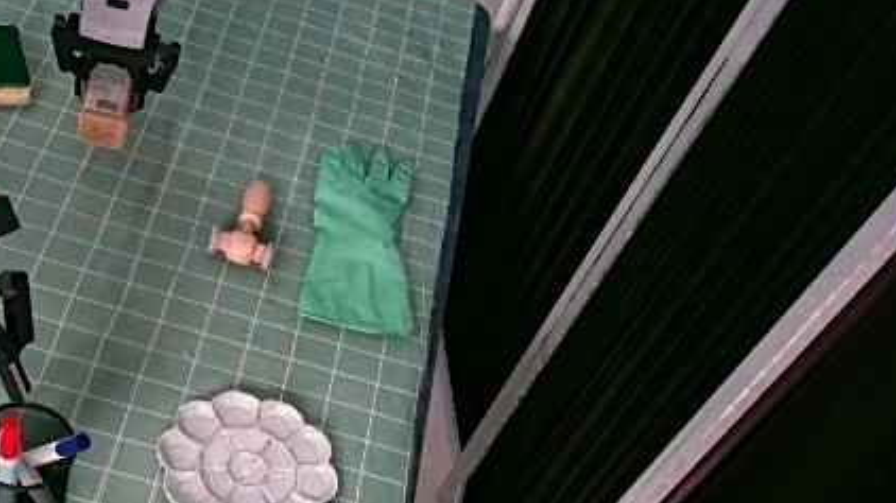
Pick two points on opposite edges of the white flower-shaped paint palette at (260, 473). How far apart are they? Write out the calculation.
Real span ≈ 17.9 cm
Endpoints: (157, 447), (335, 492)
Span in the image = sqrt((335 - 157)^2 + (492 - 447)^2) = 184 px
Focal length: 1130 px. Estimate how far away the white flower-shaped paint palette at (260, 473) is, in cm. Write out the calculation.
Distance from the camera = focal length * real span / span in the image = 1130 * 17.9 / 184 = 109.9 cm
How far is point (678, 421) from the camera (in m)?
0.965
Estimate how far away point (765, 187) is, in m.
0.992
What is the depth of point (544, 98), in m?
1.757
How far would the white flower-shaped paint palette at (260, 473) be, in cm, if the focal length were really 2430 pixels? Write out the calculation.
Distance from the camera = focal length * real span / span in the image = 2430 * 17.9 / 184 = 236.4 cm
